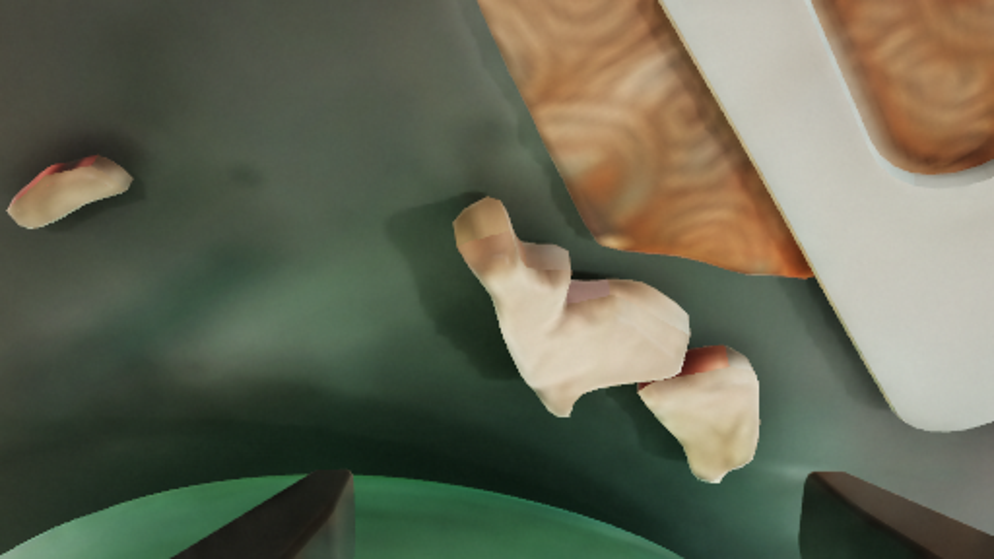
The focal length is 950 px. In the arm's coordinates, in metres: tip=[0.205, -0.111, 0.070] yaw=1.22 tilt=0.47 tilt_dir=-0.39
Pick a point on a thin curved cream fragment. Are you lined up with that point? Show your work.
Thin curved cream fragment: at (88, 173)
Where the gripper would land: (557, 171)
Offset right in the picture ≈ -0.076 m
Offset up in the picture ≈ 0.003 m
Picture right, in the arm's axes = (cos(yaw), sin(yaw)) = (cos(1.22), sin(1.22)) = (0.344, 0.939)
Picture up, in the arm's axes = (-sin(yaw), cos(yaw)) = (-0.939, 0.344)
Move = offset right × picture right + offset up × picture up = -0.076 × (0.344, 0.939) + 0.003 × (-0.939, 0.344) = (-0.029, -0.070) m
Goal = tip + move = (0.205, -0.111) + (-0.029, -0.070) = (0.176, -0.181) m
Distance to move = √((-0.029)² + (-0.070)²) = 0.076 m
Lined up (within 0.02 m)? 0.076 ≥ 0.02, so no
